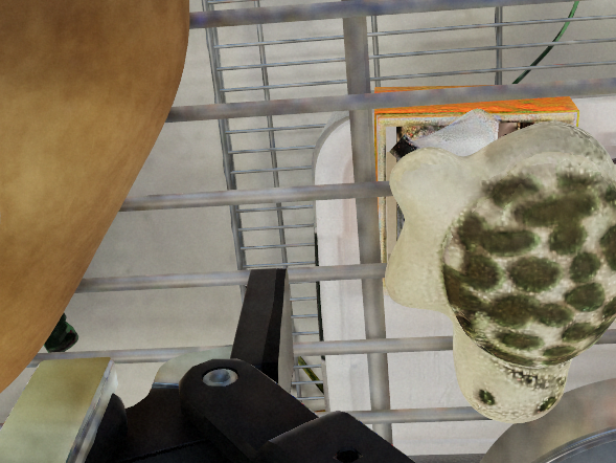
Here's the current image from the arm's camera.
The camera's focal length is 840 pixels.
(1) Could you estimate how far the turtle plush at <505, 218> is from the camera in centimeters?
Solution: 15.5 cm.
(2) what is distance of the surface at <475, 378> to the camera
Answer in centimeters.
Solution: 18.0 cm.
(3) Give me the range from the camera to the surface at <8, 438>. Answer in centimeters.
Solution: 10.0 cm.
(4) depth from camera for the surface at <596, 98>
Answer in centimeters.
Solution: 59.4 cm.
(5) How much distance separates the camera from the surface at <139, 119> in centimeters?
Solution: 15.2 cm.
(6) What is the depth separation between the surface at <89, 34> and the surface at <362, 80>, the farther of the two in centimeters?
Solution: 4.2 cm.
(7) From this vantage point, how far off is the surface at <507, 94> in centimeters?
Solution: 17.6 cm.
